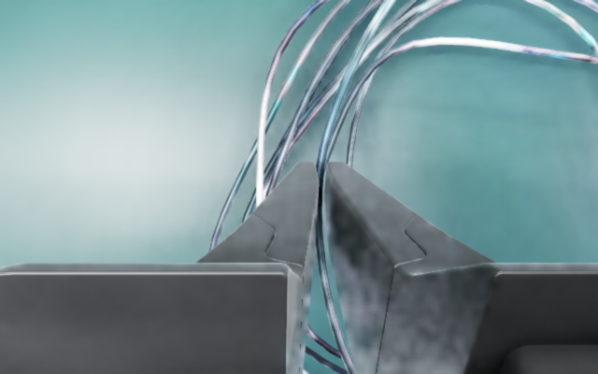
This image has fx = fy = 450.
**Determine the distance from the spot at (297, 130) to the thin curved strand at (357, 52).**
roughly 4.4 centimetres

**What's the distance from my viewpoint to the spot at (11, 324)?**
Roughly 4.0 centimetres.

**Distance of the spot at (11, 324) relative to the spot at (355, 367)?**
About 6.3 centimetres apart.

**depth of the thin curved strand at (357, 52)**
11.1 centimetres, roughly.

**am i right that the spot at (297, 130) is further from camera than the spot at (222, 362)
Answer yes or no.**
Yes

